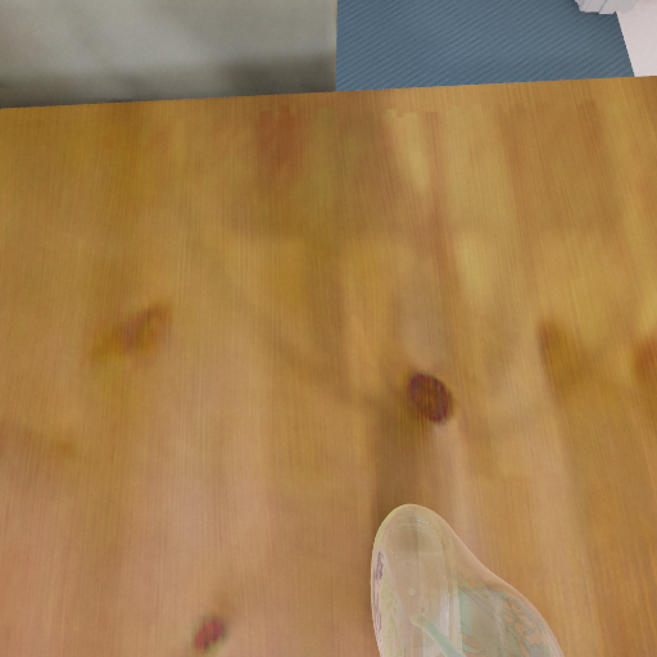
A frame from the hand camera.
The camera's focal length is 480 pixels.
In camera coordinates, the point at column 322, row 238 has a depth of 26.7 cm.
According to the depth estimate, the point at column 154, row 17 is 27.4 cm from the camera.
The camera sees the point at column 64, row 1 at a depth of 26.0 cm.
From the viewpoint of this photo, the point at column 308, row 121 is 28.8 cm away.
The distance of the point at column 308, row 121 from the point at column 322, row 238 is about 7.8 cm.
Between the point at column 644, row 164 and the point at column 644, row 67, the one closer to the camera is the point at column 644, row 164.
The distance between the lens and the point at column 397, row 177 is 27.7 cm.
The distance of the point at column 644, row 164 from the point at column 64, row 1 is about 33.9 cm.
